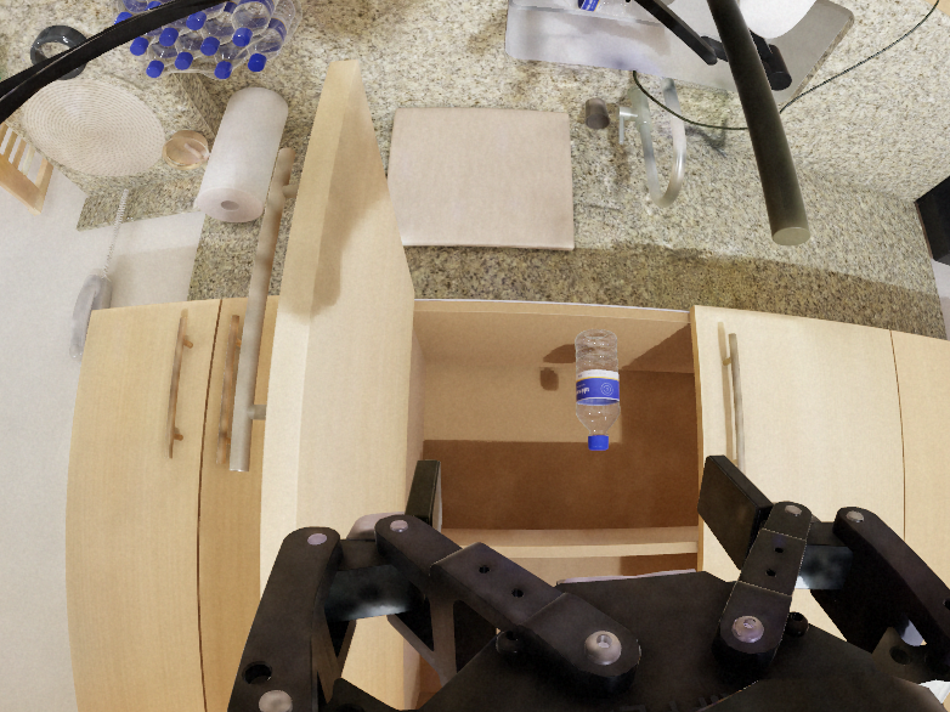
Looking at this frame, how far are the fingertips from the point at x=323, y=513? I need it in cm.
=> 16.0 cm
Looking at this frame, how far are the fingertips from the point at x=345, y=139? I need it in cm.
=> 23.9 cm
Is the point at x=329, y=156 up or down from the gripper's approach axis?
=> up
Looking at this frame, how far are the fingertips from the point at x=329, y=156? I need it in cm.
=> 22.0 cm
